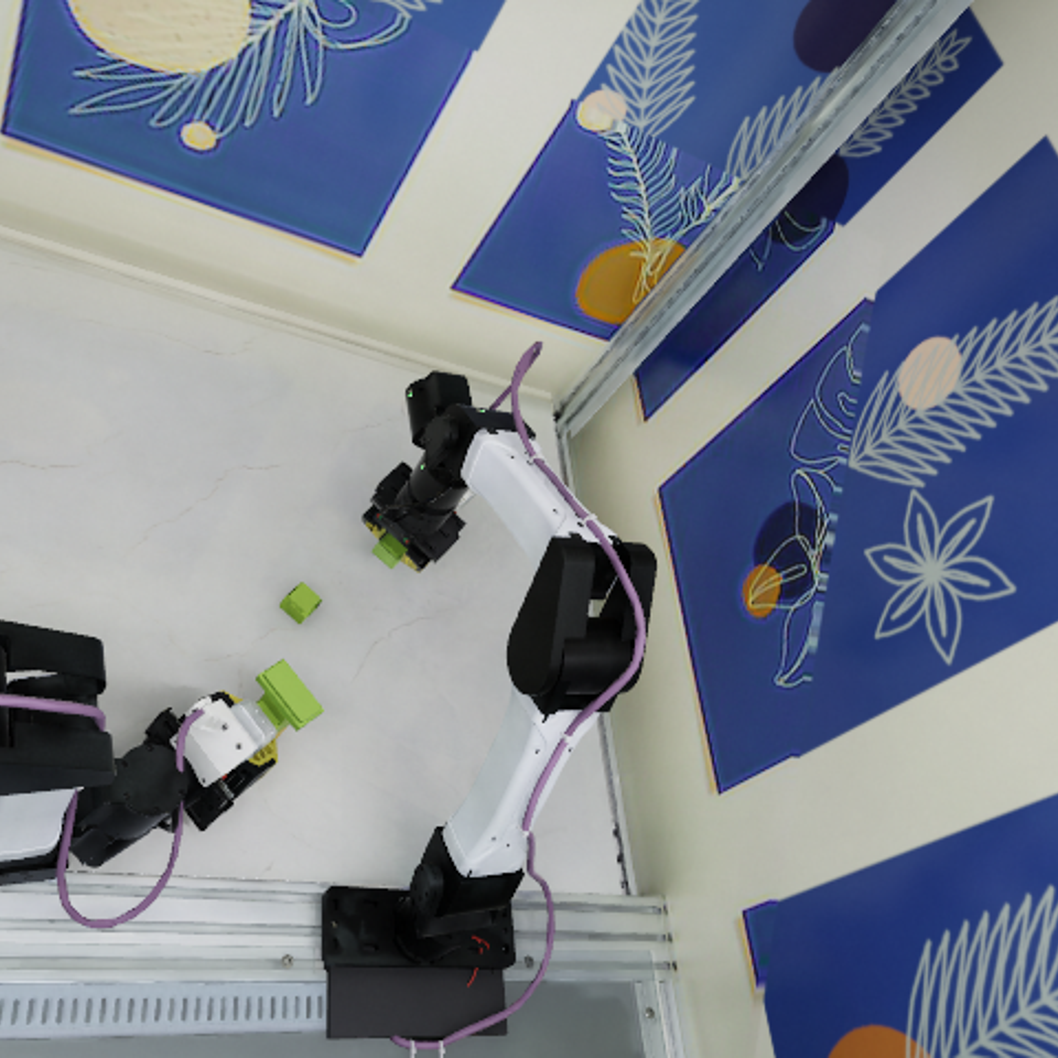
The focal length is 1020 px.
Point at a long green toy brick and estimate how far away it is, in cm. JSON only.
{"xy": [274, 677], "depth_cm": 95.5}
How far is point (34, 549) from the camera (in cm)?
102.1
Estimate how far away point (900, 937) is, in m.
0.891
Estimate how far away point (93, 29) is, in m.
1.028
